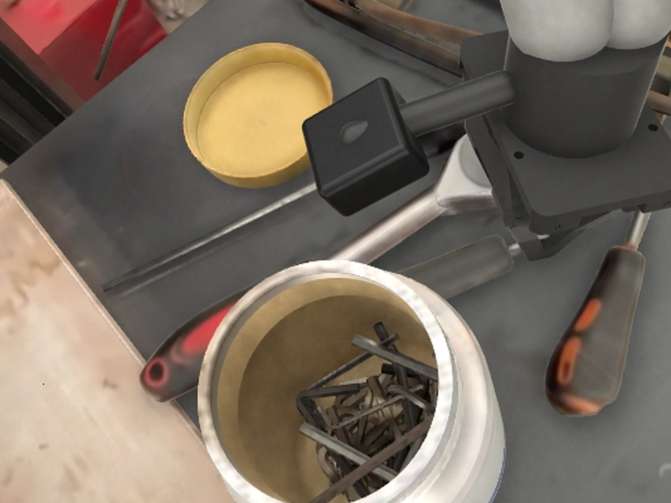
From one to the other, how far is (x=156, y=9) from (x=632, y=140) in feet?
4.797

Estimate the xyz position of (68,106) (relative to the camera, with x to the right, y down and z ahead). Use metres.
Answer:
(-0.308, -0.168, 0.913)

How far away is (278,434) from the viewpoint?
0.369m

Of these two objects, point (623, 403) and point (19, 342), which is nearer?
point (623, 403)

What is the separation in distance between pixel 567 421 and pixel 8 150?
0.730 metres

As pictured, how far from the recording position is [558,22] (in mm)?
259

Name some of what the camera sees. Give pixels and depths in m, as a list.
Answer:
- yellow jar lid (247, 113): 0.478 m

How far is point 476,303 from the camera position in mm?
404

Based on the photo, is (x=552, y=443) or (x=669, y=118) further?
(x=669, y=118)

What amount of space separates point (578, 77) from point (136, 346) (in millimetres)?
283

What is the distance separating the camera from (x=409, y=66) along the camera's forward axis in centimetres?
46.6

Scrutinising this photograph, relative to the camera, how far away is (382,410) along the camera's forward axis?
1.178ft

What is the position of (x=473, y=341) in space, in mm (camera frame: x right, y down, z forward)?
(49, 32, 278)

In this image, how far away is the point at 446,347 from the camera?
0.810ft

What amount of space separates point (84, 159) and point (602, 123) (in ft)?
1.087

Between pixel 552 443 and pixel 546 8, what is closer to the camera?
pixel 546 8

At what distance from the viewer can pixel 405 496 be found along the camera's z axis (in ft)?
0.802

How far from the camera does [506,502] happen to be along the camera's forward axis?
0.366m
